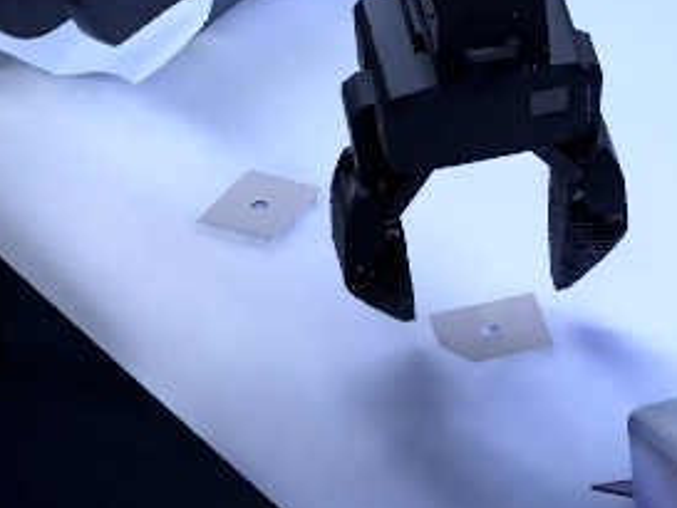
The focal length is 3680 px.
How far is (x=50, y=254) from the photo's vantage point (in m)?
1.602

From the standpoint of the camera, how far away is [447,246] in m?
1.575

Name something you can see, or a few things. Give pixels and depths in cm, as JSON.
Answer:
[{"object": "small flat tag", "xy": [519, 320], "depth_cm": 152.1}]

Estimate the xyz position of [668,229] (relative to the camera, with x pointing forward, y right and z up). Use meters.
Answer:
(1.577, 0.142, 0.011)

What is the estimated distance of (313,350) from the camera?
151.9cm

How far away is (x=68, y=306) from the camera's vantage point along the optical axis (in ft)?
5.179

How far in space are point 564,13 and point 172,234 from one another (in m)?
0.275

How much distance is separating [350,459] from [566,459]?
0.088 metres

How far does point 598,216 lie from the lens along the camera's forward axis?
146.4 centimetres

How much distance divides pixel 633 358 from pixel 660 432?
124 millimetres

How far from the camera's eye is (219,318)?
1545mm

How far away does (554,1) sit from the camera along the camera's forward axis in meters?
1.387

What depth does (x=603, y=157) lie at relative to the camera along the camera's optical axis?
4.709 ft

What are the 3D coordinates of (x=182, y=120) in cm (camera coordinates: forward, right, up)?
(167.1, -7.1, 6.1)

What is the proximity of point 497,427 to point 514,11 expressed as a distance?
21.9 cm
